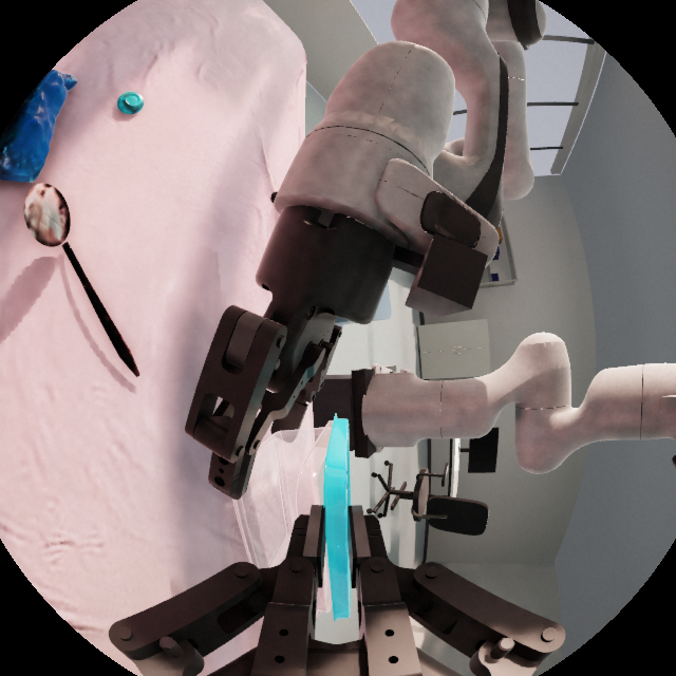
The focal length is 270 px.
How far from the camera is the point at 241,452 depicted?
96 mm

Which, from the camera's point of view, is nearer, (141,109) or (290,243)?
(290,243)

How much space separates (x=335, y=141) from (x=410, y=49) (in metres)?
0.106

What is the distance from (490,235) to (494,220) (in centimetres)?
11.9

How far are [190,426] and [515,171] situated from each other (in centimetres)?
55.2

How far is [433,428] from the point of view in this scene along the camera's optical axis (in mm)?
431

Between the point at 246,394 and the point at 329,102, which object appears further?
the point at 329,102

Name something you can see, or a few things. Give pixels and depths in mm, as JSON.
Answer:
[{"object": "spoon", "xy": [52, 225], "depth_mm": 99}, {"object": "small teal cap", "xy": [138, 104], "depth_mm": 138}, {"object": "turquoise-rimmed lid", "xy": [335, 483], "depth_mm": 115}]

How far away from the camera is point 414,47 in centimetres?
10.1

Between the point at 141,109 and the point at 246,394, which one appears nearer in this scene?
the point at 246,394

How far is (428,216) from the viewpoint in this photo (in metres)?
0.113

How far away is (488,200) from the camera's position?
0.184 m

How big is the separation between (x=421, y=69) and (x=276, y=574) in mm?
264

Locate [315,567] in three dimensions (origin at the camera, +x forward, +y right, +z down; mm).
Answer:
(74, -8, 84)

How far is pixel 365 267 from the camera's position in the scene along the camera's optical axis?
0.128m

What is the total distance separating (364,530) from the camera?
0.299 ft

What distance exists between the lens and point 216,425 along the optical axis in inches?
3.86

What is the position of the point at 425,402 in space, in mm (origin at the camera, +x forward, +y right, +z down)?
(441, 150, 112)
